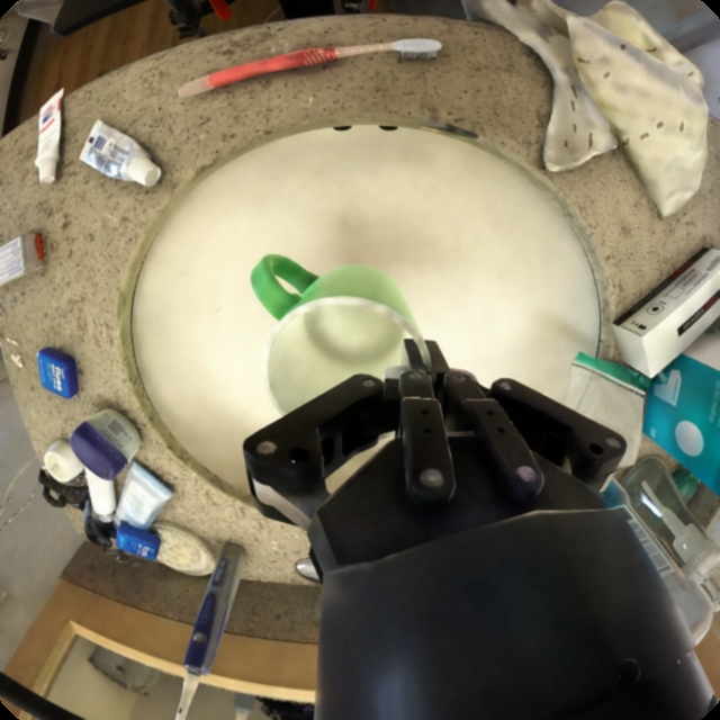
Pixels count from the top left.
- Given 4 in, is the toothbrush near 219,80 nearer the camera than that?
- no
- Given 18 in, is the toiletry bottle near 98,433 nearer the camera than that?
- yes
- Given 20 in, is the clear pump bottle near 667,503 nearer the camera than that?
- yes
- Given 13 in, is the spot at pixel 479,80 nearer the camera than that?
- yes
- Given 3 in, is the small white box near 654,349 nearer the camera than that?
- no
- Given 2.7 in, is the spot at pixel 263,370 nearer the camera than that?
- no
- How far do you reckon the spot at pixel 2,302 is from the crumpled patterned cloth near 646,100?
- 24.2 in
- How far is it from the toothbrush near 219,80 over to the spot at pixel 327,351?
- 8.4 in
